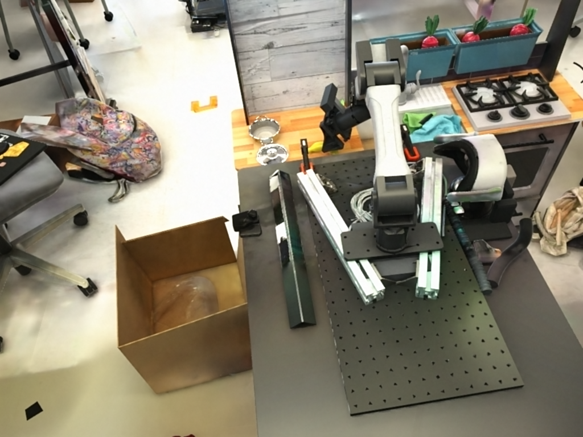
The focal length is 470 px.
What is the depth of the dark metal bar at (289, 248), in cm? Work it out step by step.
Real span ~ 5.2 cm
Edges: (279, 250), (302, 246)
Span in pixels = sqrt((302 - 279)**2 + (250 - 246)**2) = 23 px
Distance from the camera = focal length * real span / span in pixels = 470 * 5.2 / 23 = 106.3 cm
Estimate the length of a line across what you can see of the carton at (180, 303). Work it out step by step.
Real span ~ 52.9 cm
Edges: (174, 227), (187, 386)
Span in pixels = sqrt((187 - 174)**2 + (386 - 227)**2) = 160 px
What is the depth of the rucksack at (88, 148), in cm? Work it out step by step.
Real span ~ 40.9 cm
Edges: (68, 173), (121, 109)
Span in pixels = sqrt((121 - 68)**2 + (173 - 109)**2) = 83 px
Distance from the camera = focal length * real span / span in pixels = 470 * 40.9 / 83 = 231.6 cm
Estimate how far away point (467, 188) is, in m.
0.954
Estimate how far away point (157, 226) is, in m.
2.055
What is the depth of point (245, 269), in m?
1.017
